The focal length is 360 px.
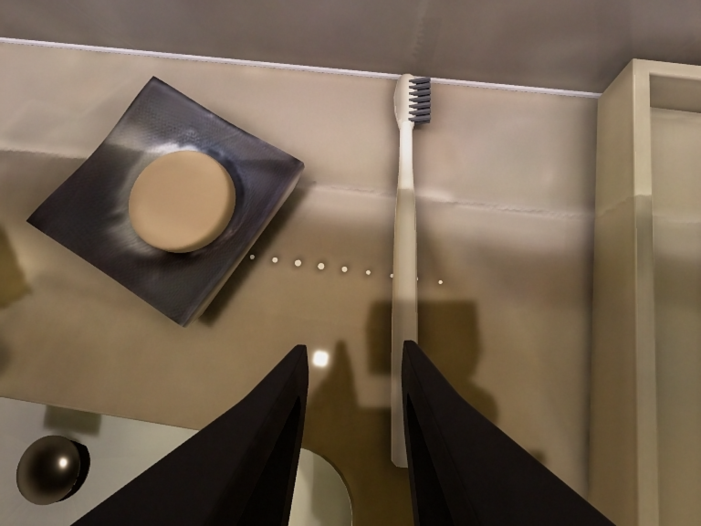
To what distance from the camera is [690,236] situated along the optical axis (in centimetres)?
16.3

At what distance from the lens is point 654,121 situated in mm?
176

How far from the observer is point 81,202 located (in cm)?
16.7

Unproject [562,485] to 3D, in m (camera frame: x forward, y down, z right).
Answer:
(0.050, 0.030, 0.029)

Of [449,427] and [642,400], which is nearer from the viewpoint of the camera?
[449,427]

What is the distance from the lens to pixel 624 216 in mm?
152

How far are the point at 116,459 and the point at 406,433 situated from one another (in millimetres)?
312

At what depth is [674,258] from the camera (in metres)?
0.161

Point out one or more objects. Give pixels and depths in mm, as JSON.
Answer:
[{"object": "dark soap dish", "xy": [101, 200], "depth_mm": 170}, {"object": "white toothbrush", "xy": [405, 279], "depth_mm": 164}, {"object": "beige soap bar", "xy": [186, 186], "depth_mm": 163}]

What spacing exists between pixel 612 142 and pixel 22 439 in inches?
18.40

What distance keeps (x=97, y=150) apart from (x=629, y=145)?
0.239 m

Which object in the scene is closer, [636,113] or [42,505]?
[636,113]

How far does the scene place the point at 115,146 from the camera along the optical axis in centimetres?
17.3

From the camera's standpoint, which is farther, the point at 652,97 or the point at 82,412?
the point at 82,412

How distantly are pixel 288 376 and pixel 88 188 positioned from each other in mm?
148

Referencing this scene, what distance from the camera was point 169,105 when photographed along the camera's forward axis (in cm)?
17.4

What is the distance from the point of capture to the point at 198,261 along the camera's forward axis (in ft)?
0.530

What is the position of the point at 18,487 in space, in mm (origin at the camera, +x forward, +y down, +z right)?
(287, 176, -260)
